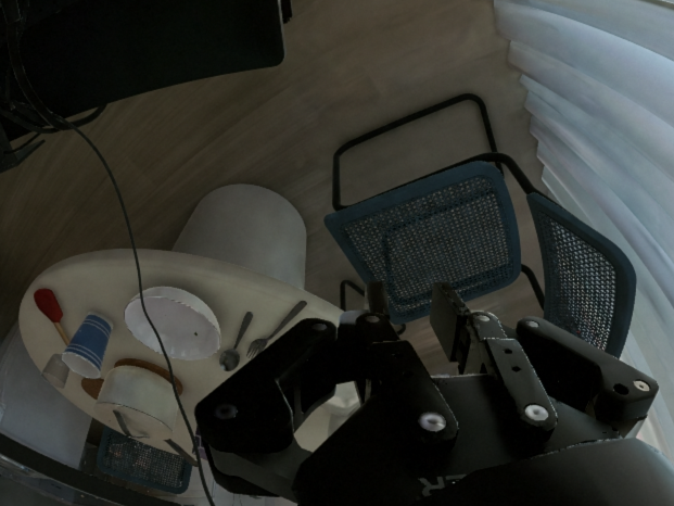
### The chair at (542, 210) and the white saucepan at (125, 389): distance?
0.917 m.

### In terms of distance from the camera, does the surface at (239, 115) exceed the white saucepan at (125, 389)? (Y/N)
Y.

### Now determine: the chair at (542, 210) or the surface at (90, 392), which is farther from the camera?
The surface at (90, 392).

